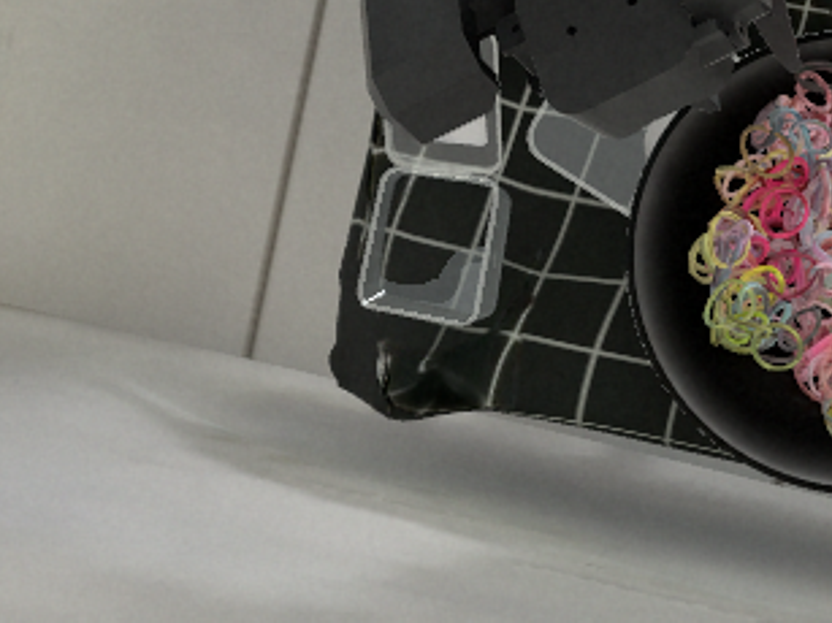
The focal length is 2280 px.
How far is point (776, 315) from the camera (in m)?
0.953
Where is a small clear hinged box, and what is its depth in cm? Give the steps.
Position in the image: (440, 302)
Edge pixels: (376, 195), (508, 215)
Size in pixels = sqrt((508 - 376)**2 + (215 - 195)**2) = 134 px
Actual size ~ 5.8 cm
Depth = focal length * actual size / size in pixels = 2280 * 5.8 / 134 = 98.7 cm
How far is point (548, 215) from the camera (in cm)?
98.3
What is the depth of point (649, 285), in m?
0.915
